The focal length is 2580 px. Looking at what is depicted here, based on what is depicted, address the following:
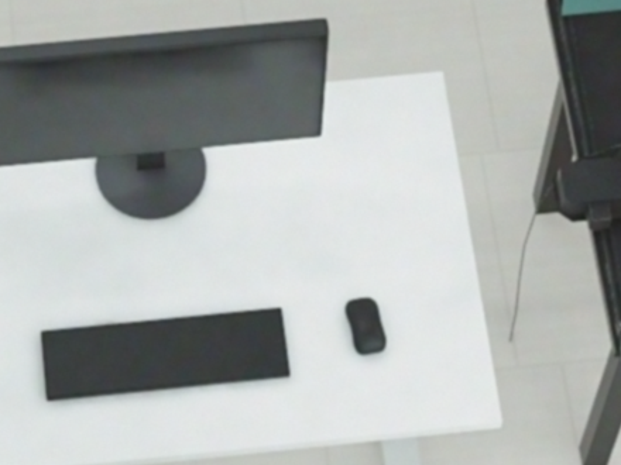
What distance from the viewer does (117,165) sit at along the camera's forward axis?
4602 millimetres

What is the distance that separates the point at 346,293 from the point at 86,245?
0.47 m

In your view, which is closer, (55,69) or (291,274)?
(55,69)

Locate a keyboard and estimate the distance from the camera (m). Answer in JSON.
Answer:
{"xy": [264, 341], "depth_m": 4.447}

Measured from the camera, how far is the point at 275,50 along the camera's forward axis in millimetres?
4217

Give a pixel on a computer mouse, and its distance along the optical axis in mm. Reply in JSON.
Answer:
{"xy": [366, 316], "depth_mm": 4455}

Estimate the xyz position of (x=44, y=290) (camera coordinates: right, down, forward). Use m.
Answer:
(-0.464, 0.102, 4.498)

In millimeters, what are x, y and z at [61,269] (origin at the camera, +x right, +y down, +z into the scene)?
(-436, 65, 4518)

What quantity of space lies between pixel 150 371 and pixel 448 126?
725 millimetres

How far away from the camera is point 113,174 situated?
459.5 cm

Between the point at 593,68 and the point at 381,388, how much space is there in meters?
0.75

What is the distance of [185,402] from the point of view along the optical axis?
4411mm

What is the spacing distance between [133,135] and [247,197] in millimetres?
282

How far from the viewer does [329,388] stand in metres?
4.43

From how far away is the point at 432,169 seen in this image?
4.63 m

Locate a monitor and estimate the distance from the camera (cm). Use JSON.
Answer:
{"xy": [153, 128], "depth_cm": 440.0}

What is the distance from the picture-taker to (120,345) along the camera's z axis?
4.43 metres

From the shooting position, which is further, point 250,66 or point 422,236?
point 422,236

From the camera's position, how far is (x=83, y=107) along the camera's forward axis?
14.132 ft
